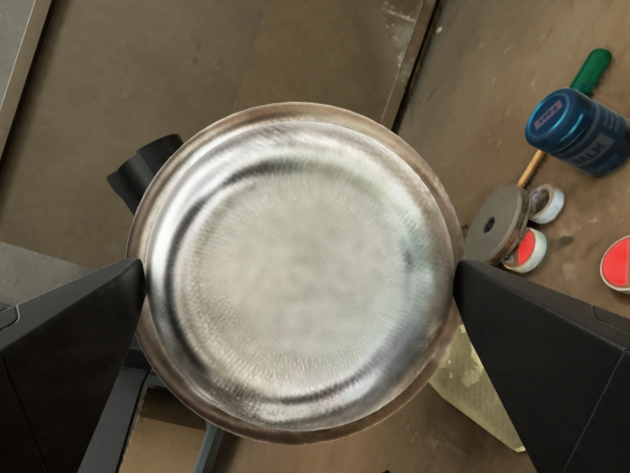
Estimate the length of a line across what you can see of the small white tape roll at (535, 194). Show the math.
True span ~ 5.0 cm
Edge pixels: (546, 223), (547, 184)
Apparent span = sqrt((547 - 546)**2 + (223 - 184)**2) = 39 px
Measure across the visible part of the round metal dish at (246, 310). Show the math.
True span ~ 10.4 cm
Edge pixels: (276, 103), (319, 443)
Apparent span = sqrt((319 - 276)**2 + (443 - 103)**2) = 343 px
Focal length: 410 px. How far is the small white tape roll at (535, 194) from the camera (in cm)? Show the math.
Distance from the camera = focal length * true span / apparent span = 410 * 5.0 / 39 = 52.6 cm
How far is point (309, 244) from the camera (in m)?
0.106
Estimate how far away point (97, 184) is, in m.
0.952
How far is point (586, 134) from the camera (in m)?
0.436
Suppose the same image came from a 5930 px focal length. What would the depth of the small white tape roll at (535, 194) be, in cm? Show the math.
Distance from the camera = focal length * true span / apparent span = 5930 * 5.0 / 39 = 760.3 cm
